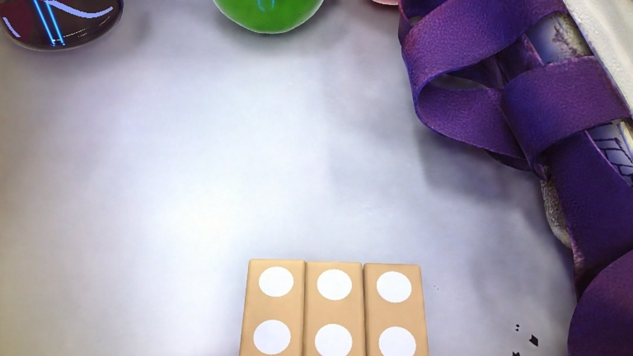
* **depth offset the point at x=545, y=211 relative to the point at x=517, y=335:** 4 cm
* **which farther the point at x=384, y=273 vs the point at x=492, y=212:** the point at x=492, y=212
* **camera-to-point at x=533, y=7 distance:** 26 cm
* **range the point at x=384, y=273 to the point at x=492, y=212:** 11 cm
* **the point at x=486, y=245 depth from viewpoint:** 27 cm
